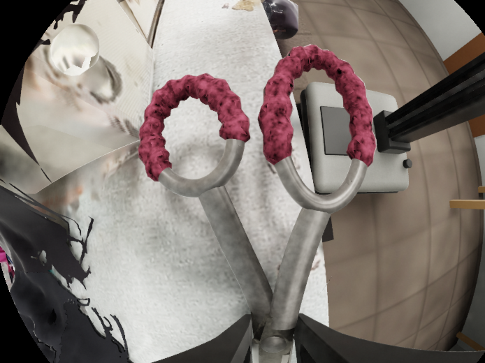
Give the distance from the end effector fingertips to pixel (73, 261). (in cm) about 16.3 cm
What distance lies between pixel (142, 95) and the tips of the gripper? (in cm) about 13.7 cm
